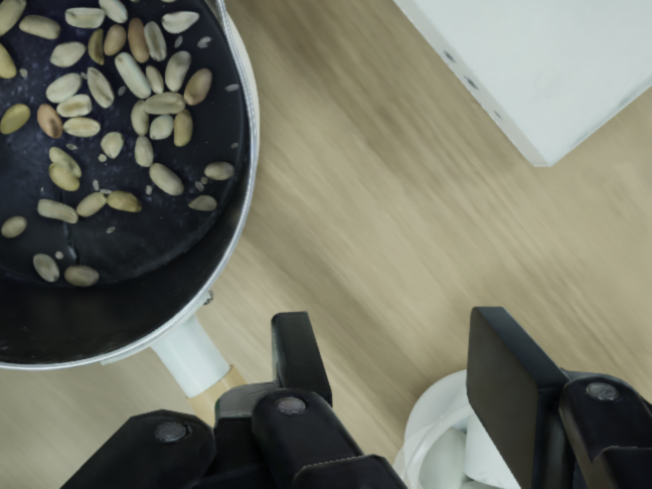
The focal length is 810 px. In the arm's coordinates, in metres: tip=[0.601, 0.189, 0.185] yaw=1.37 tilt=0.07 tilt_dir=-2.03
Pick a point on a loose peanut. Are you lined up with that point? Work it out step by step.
Loose peanut: at (50, 208)
Going straight down, the gripper lands at: (327, 170)
Offset right in the image ≈ -0.121 m
Offset up in the image ≈ -0.014 m
Image right, in the arm's axes = (cos(yaw), sin(yaw)) = (cos(1.37), sin(1.37)) = (0.199, 0.980)
Image up, in the arm's axes = (-sin(yaw), cos(yaw)) = (-0.980, 0.199)
Move = offset right × image right + offset up × image up = -0.121 × (0.199, 0.980) + (-0.014) × (-0.980, 0.199) = (-0.010, -0.121) m
New position = tip + move = (0.601, 0.189) + (-0.010, -0.121) = (0.591, 0.068) m
Length of the move = √((-0.010)² + (-0.121)²) = 0.121 m
Lined up (within 0.02 m)? 0.121 ≥ 0.02, so no
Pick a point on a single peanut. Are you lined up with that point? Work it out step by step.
Single peanut: at (55, 129)
Going straight down, the gripper lands at: (327, 170)
Offset right in the image ≈ -0.116 m
Offset up in the image ≈ 0.021 m
Image right, in the arm's axes = (cos(yaw), sin(yaw)) = (cos(1.37), sin(1.37)) = (0.199, 0.980)
Image up, in the arm's axes = (-sin(yaw), cos(yaw)) = (-0.980, 0.199)
Move = offset right × image right + offset up × image up = -0.116 × (0.199, 0.980) + 0.021 × (-0.980, 0.199) = (-0.044, -0.110) m
New position = tip + move = (0.601, 0.189) + (-0.044, -0.110) = (0.557, 0.079) m
Length of the move = √((-0.044)² + (-0.110)²) = 0.118 m
Lined up (within 0.02 m)? 0.118 ≥ 0.02, so no
